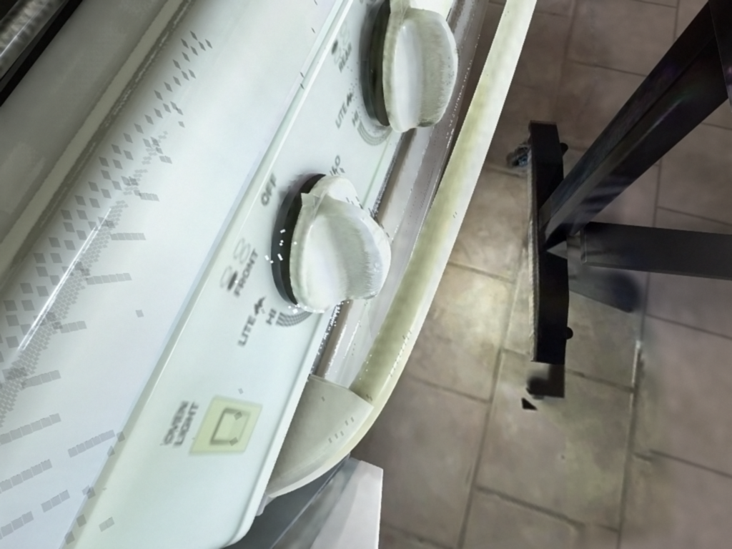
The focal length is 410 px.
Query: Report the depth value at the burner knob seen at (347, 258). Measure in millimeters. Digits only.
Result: 144
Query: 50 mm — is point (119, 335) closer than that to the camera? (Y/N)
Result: N
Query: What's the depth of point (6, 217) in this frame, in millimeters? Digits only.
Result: 89
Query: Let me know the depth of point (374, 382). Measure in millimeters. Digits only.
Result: 197
